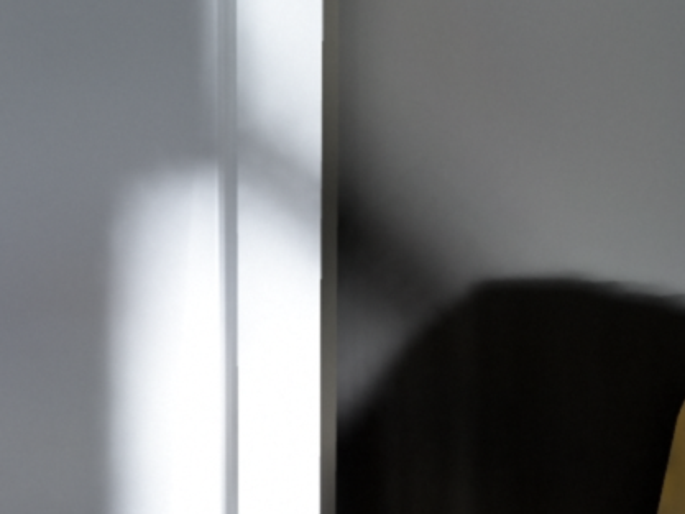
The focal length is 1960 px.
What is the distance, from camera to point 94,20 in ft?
0.318

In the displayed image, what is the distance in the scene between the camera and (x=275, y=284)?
98 millimetres

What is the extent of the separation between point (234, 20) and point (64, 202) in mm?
12

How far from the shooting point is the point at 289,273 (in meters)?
0.098

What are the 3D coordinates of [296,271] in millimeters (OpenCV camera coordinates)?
(-2, 1, 98)

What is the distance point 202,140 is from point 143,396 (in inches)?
0.51

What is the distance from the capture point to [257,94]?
0.322 ft

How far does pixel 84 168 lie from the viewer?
0.316 feet

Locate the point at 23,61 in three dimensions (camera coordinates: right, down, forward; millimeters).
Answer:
(-16, -10, 97)

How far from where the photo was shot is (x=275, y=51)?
0.323 ft

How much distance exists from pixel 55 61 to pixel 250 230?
0.50 inches

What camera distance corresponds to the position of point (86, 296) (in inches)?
3.78

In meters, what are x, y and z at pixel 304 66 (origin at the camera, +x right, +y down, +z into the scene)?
(-0.002, -0.009, 0.098)

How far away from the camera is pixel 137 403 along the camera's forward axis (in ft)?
0.315

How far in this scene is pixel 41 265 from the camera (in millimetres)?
96
